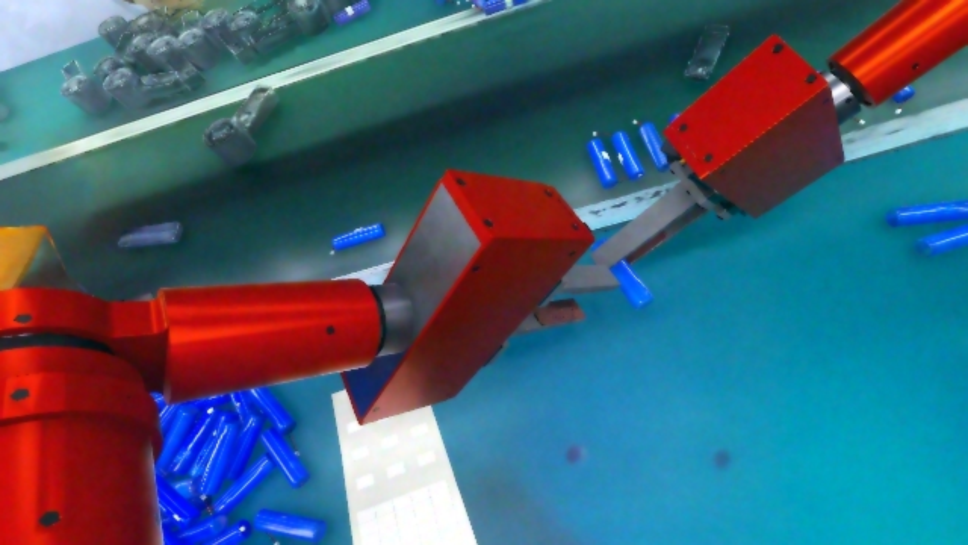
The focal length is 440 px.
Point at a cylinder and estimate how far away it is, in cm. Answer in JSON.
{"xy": [288, 462], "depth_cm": 43.2}
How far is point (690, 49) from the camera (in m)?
0.609
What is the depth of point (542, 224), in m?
0.202
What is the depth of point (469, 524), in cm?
39.3
